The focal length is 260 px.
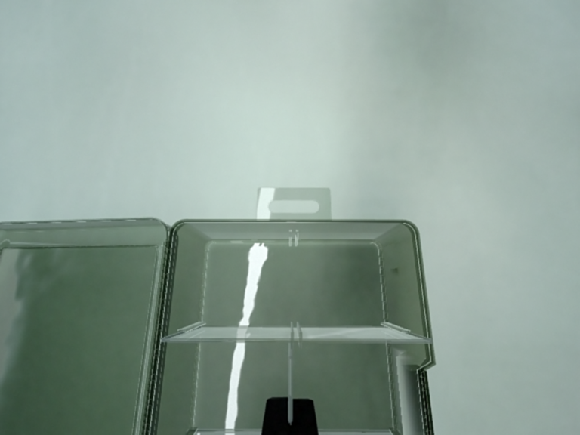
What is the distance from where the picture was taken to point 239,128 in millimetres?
185

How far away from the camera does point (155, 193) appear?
0.172m

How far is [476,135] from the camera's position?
183 millimetres

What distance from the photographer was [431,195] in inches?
6.76

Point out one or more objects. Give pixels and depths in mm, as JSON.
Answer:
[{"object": "short clear divider", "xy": [291, 376], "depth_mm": 89}, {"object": "long clear divider", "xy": [350, 335], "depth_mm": 118}]

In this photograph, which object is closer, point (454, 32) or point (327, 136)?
point (327, 136)

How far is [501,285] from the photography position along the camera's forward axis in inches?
6.18

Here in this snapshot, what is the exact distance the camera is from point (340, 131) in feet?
0.604

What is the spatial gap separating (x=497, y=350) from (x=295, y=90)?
21.0 centimetres

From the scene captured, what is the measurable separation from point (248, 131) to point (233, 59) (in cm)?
6.4

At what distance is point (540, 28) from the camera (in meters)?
0.207

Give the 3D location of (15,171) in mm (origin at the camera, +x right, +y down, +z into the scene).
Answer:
(-186, -32, 176)

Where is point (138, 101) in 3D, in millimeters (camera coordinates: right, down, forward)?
(-111, -85, 190)

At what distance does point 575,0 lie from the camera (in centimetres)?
21.5

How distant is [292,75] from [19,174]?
0.663 feet

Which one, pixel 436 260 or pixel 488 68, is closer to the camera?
pixel 436 260

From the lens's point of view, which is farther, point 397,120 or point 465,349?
point 397,120

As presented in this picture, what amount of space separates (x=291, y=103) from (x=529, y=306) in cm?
19.9
